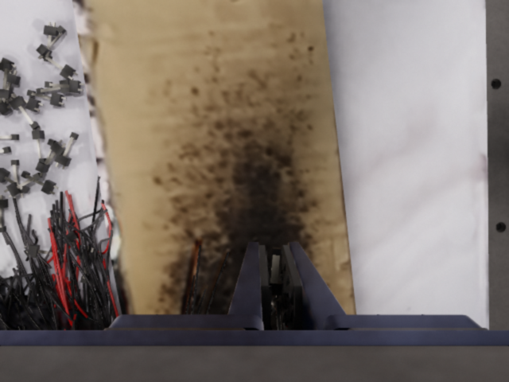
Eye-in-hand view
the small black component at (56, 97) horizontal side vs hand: left
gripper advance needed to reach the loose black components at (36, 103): 64 mm
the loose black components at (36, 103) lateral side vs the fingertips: left
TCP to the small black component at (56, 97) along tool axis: 64 mm
